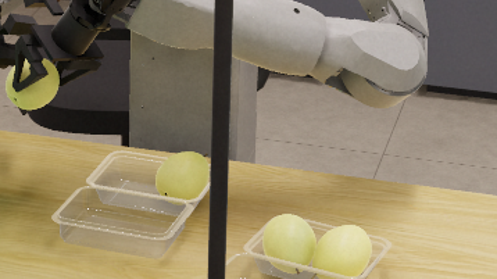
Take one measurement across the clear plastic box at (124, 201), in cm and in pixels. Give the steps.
Physical size ~ 18.0 cm
Edge pixels: (73, 192), (191, 213)
Size in pixels = sqrt((191 - 73)**2 + (213 - 192)**2) = 120 px
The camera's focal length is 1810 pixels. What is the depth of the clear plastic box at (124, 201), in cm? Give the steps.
Depth = focal length * physical size / size in pixels = 1810 * 18.0 / 120 = 271.5 cm
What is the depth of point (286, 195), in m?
2.78
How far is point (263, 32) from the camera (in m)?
2.57
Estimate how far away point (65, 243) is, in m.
2.62
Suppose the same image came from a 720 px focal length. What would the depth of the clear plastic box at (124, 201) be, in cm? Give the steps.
Depth = focal length * physical size / size in pixels = 720 * 18.0 / 120 = 108.0 cm
